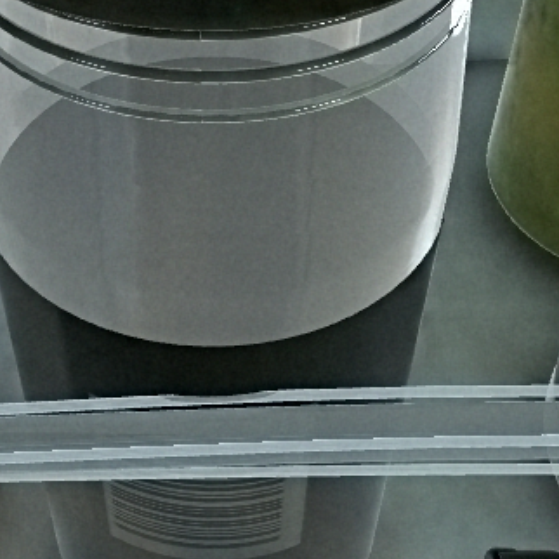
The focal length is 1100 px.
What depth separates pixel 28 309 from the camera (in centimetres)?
14.4

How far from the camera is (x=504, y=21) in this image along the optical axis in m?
0.344

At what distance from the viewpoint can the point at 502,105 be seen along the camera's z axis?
0.952 feet

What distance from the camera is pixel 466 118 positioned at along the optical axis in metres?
0.335
